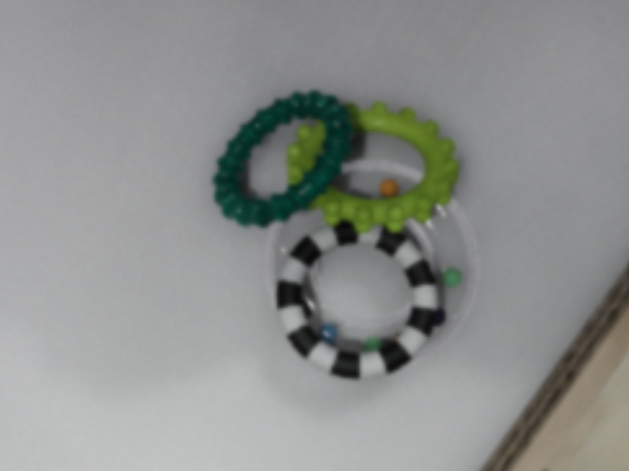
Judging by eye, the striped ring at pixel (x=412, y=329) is 388 mm from the camera.
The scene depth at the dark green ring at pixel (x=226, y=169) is 416 mm.
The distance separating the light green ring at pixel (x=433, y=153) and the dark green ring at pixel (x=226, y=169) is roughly 83 mm.
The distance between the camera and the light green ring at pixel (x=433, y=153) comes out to 408 mm.
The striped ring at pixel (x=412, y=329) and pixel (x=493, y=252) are 60 mm apart.
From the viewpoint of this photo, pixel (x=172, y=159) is 432 mm away.
